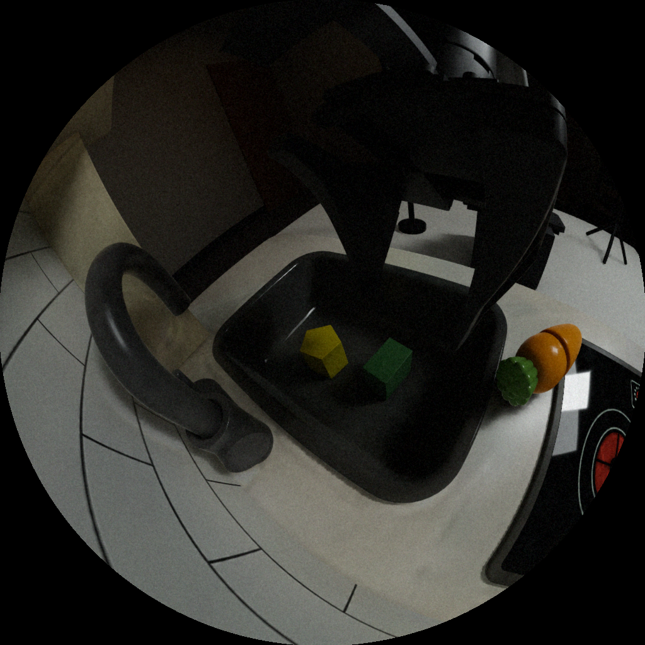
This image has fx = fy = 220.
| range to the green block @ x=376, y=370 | 17.7 centimeters |
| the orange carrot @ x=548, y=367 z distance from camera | 7.8 centimeters |
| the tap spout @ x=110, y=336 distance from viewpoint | 5.7 centimeters |
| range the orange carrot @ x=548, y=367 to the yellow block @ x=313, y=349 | 18.7 centimeters |
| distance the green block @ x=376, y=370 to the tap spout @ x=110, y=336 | 17.6 centimeters |
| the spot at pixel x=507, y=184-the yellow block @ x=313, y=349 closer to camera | the spot at pixel x=507, y=184 |
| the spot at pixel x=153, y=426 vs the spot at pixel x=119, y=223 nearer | the spot at pixel x=153, y=426 |
